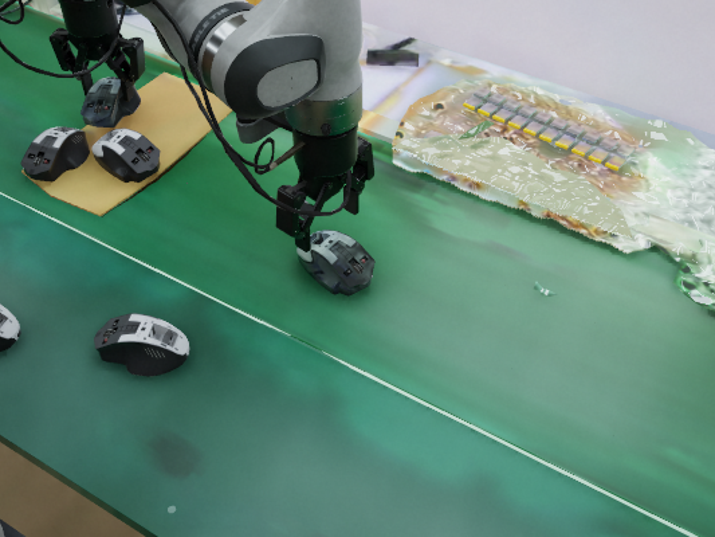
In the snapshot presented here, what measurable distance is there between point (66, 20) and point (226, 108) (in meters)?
0.288

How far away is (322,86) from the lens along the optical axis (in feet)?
3.096

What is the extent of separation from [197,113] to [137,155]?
167 millimetres

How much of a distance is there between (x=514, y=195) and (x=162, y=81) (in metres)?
0.630

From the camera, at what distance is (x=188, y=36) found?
35.78 inches

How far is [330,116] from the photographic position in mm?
970

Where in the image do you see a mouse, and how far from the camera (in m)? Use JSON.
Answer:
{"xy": [109, 106], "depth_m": 1.360}

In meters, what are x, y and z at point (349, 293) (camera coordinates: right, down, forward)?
(-0.011, 0.032, 1.166)

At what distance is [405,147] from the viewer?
1.325 metres

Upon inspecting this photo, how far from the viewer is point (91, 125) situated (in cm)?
136.6

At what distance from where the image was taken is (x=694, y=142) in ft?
4.571

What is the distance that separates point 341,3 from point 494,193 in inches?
19.23

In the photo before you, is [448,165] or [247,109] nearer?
[247,109]

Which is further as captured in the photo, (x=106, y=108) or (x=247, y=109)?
(x=106, y=108)

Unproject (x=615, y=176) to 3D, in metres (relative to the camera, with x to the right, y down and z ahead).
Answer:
(0.379, -0.135, 1.333)

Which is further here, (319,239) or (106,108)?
(106,108)

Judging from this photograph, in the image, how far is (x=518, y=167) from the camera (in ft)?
4.189

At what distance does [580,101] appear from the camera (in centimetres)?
147.6
